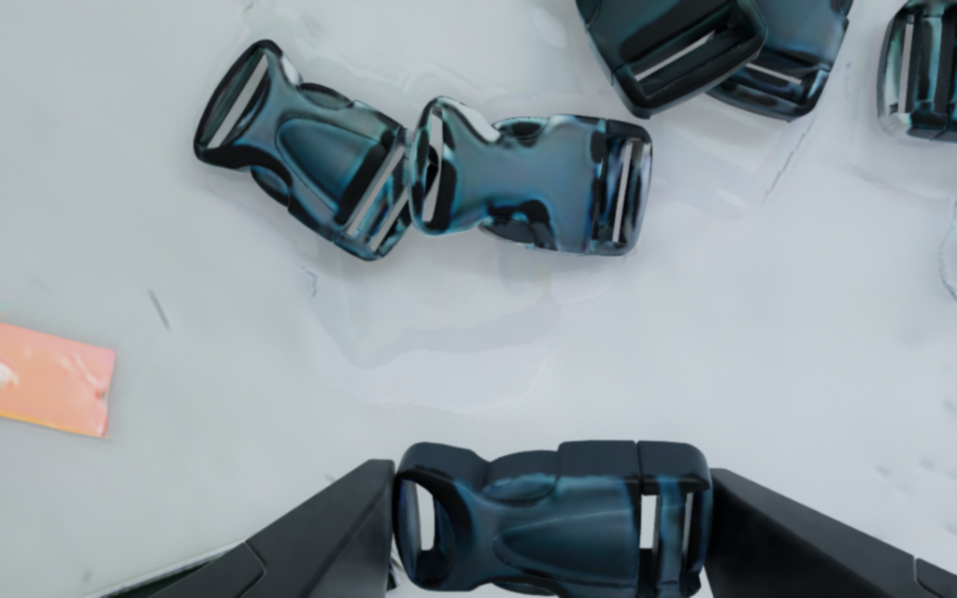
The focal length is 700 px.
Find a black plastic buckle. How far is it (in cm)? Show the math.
Pixel: (528, 543)
Edge pixels: (391, 519), (711, 519)
Size in pixels = 711 - 391 = 320 px
Real size ≈ 4.6 cm
Distance = focal length · real size / size in pixels = 700 · 4.6 / 320 = 10.1 cm
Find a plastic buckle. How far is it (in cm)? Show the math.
Pixel: (557, 194)
Edge pixels: (408, 162), (648, 195)
Size in pixels = √((648 - 408)² + (195 - 162)²) = 242 px
Real size ≈ 4.8 cm
Distance = focal length · real size / size in pixels = 700 · 4.8 / 242 = 13.9 cm
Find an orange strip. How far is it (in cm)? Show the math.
Pixel: (64, 400)
Edge pixels: (44, 425), (63, 338)
Size in pixels = √((63 - 44)² + (425 - 338)²) = 89 px
Real size ≈ 1.9 cm
Distance = focal length · real size / size in pixels = 700 · 1.9 / 89 = 14.9 cm
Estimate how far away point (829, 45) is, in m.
0.14
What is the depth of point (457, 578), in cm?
10.3
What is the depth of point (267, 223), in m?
0.15
